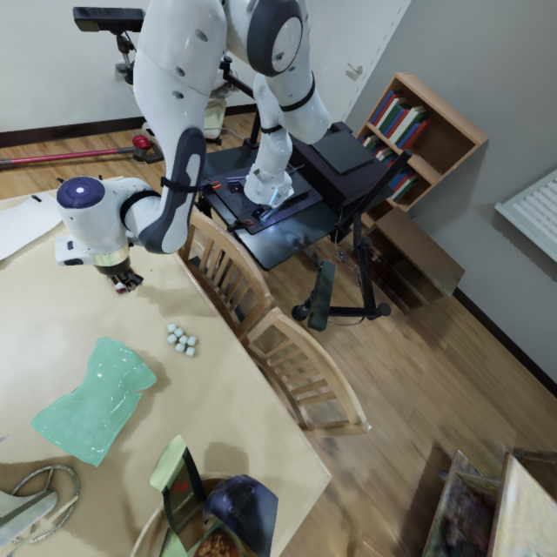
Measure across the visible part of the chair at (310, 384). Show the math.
True size ≈ 45.8 cm
Endpoints: (263, 318), (346, 435)
Size in pixels = √((346 - 263)² + (435 - 318)²) = 143 px
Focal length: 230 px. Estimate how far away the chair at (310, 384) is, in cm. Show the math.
Distance from the camera = focal length · true size / size in pixels = 230 · 45.8 / 143 = 73.7 cm
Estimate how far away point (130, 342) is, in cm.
68.0
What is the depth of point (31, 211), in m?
0.751
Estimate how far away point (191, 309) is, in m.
0.781
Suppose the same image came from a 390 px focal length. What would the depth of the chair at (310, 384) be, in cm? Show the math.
Distance from the camera = focal length · true size / size in pixels = 390 · 45.8 / 143 = 124.9 cm
